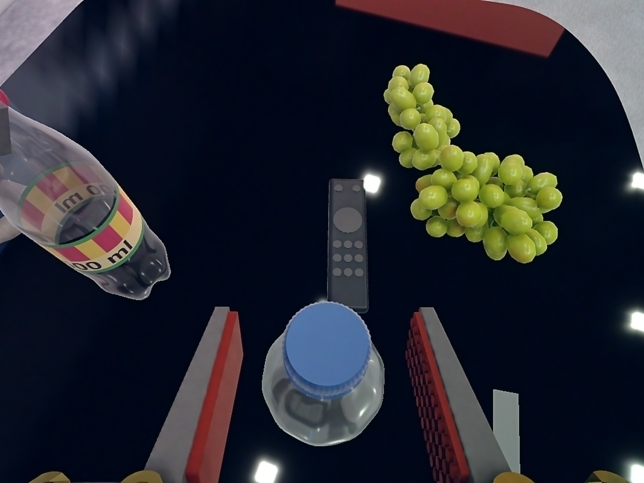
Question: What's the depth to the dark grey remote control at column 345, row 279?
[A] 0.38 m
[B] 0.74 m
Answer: [A] 0.38 m

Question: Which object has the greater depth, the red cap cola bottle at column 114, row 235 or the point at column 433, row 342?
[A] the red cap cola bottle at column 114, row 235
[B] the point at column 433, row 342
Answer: [A] the red cap cola bottle at column 114, row 235

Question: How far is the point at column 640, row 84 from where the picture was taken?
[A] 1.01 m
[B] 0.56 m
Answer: [A] 1.01 m

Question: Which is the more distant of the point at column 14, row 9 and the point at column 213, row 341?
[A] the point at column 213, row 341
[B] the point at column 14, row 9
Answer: [B] the point at column 14, row 9

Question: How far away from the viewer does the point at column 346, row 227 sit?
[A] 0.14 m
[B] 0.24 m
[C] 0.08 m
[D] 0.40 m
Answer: [D] 0.40 m

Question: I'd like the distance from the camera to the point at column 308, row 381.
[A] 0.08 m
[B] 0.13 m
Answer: [B] 0.13 m

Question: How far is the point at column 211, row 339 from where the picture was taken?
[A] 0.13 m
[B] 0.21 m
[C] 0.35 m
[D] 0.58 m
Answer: [A] 0.13 m

